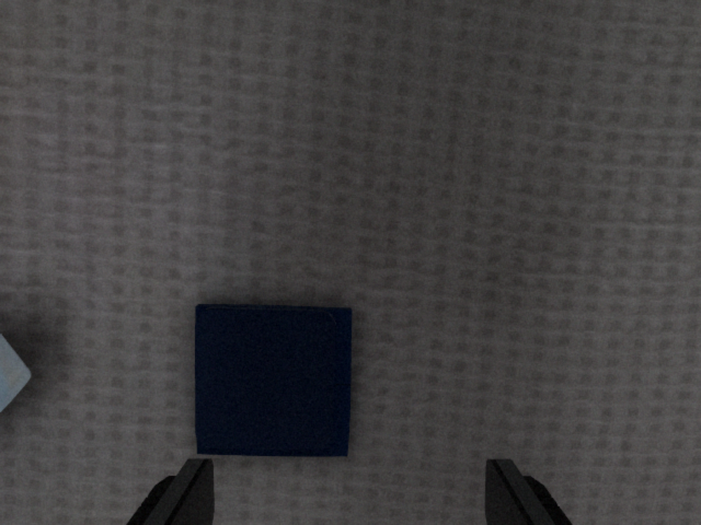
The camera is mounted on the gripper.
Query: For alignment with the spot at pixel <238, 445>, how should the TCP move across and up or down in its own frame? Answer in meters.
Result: left by 0.047m and down by 0.012m
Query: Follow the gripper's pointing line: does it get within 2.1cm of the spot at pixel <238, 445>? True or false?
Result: false
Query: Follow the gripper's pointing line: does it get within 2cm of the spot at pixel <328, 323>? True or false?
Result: false
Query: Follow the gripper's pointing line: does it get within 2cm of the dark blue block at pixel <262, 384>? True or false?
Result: false
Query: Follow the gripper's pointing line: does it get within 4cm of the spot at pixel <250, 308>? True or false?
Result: false
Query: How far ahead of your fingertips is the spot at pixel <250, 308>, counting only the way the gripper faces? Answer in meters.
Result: about 0.046m
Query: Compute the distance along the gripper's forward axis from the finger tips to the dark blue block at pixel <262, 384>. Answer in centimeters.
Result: about 4.6cm
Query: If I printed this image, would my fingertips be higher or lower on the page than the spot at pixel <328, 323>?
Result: lower
